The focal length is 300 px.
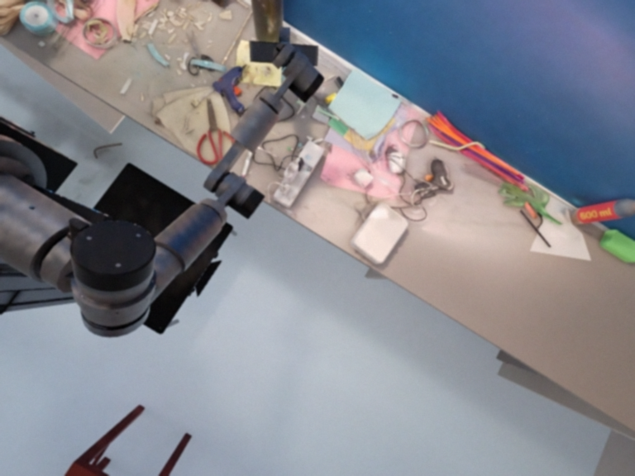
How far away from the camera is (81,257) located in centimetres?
29.1

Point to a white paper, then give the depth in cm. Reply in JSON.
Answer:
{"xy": [570, 238], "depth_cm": 94.6}

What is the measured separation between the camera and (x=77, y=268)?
29.0 centimetres

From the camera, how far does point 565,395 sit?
1.239 metres

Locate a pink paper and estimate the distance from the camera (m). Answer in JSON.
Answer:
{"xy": [346, 162], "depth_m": 0.902}

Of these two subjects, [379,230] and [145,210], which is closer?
[379,230]

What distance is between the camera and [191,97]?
869mm

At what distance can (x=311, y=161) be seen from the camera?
2.818 feet

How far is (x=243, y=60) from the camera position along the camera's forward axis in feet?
2.964

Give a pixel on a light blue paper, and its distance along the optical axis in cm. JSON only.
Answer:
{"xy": [378, 104], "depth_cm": 92.2}

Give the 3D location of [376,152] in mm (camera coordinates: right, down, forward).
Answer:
(174, -252, 897)

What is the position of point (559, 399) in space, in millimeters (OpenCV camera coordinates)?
(996, 666, 1253)

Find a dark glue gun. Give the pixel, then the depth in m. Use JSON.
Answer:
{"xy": [437, 168], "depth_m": 0.906}

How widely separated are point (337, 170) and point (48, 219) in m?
0.691

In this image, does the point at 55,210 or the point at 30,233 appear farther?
the point at 55,210

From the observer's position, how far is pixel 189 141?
85.8 centimetres

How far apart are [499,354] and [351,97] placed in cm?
152.2

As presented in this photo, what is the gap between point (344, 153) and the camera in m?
0.905

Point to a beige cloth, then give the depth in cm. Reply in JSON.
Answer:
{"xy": [164, 109], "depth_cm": 85.6}

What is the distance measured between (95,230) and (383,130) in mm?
810

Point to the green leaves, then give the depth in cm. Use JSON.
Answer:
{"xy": [537, 202], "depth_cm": 93.6}

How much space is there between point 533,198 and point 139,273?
1065mm

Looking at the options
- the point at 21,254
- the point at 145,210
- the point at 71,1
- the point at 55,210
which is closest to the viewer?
the point at 21,254
